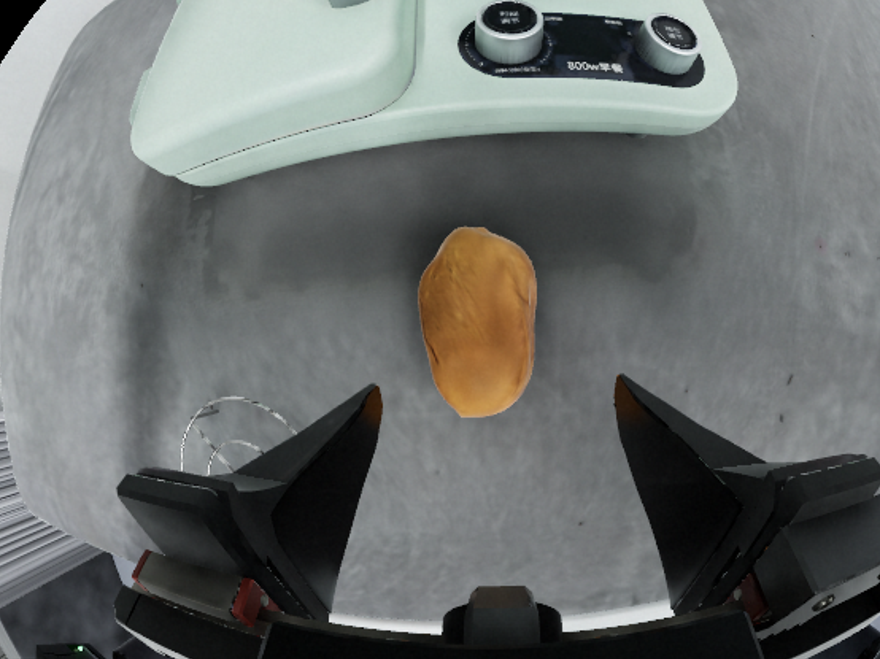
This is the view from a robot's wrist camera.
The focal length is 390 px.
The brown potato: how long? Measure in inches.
roughly 3.5in
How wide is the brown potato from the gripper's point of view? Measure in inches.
roughly 2.0in
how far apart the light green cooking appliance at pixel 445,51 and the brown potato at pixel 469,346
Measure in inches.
roughly 6.0in
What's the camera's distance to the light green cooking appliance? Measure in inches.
roughly 6.1in
